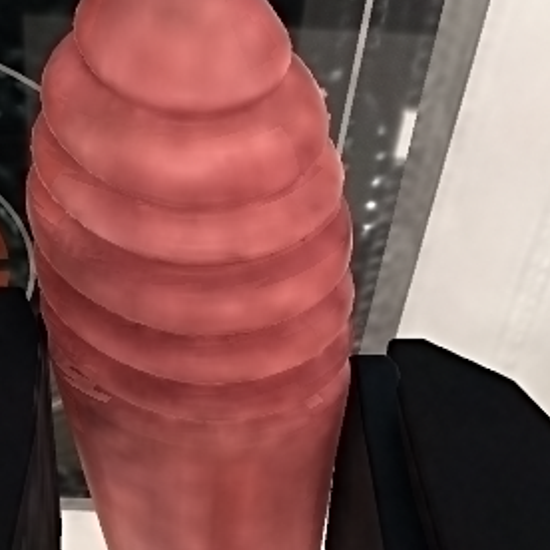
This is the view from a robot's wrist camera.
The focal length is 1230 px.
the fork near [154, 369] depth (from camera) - 8 cm
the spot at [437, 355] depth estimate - 9 cm
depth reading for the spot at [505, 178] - 23 cm
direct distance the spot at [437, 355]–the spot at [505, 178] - 15 cm
